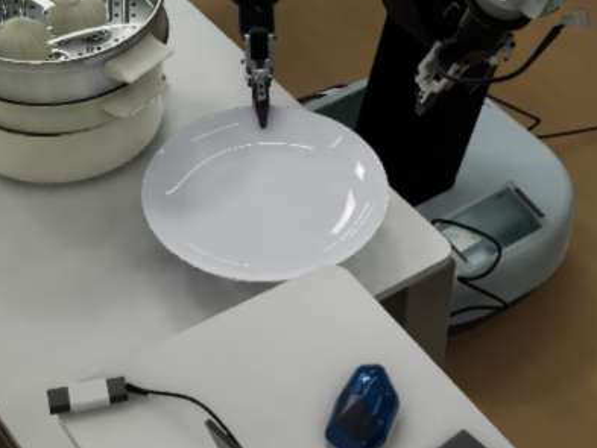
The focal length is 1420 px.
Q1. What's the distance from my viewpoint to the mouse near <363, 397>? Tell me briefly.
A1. Estimated at 133 centimeters.

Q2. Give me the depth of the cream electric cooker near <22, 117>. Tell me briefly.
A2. That's 180 centimeters.

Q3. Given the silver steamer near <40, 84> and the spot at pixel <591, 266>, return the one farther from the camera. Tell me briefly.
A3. The spot at pixel <591, 266> is deeper.

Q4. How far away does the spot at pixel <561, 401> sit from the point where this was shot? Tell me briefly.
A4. Its depth is about 256 centimeters.

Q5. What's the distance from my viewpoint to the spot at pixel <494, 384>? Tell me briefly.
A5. About 259 centimeters.

